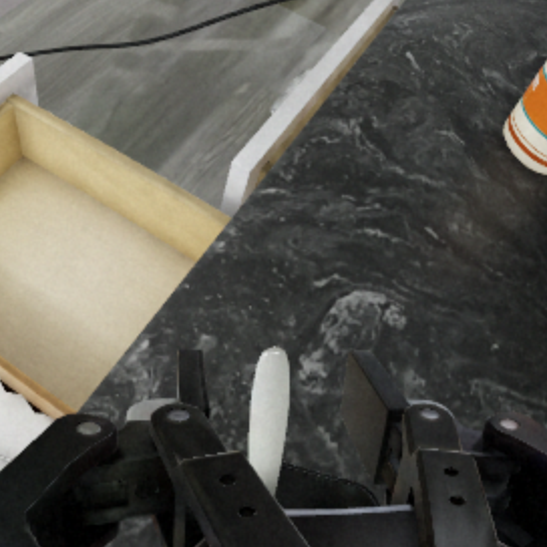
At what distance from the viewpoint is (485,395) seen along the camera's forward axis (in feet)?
1.271

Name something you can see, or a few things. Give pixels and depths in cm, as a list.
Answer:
- utensil (272, 403): 20.9 cm

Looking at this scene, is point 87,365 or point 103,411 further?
point 87,365

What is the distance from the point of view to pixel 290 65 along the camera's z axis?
182.1 centimetres

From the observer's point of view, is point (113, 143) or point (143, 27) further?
point (143, 27)

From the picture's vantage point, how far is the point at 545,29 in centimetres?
67.3

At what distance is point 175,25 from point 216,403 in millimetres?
1743

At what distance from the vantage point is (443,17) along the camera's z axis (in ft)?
2.020

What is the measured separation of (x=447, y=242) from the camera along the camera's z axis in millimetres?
445

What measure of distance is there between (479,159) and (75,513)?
47.7 cm

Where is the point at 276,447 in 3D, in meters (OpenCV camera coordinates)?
(0.002, 0.065, 0.216)

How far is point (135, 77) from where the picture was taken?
1.650m

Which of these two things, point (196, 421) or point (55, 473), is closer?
point (55, 473)

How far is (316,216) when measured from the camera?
427 mm

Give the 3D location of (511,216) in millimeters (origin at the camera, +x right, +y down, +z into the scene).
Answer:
(204, -49, 478)

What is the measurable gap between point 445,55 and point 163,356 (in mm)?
435

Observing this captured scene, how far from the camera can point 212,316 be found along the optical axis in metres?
0.369

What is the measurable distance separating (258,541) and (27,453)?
0.048m
